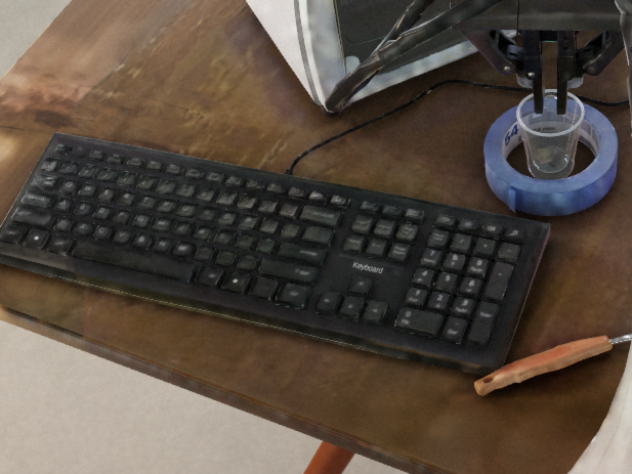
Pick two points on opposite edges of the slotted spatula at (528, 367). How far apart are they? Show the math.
Physical span ~ 10.3 cm
Opposite edges: (475, 387), (608, 339)
Span in the image = sqrt((608 - 475)**2 + (387 - 339)**2) = 141 px
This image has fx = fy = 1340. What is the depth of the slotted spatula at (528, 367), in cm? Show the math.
Depth = focal length * physical span / span in the image = 1340 * 10.3 / 141 = 97.9 cm
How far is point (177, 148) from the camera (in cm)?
118.5
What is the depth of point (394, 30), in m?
0.896
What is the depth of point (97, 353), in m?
1.071
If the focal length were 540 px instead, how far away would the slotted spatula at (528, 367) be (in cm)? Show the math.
Depth = focal length * physical span / span in the image = 540 * 10.3 / 141 = 39.4 cm
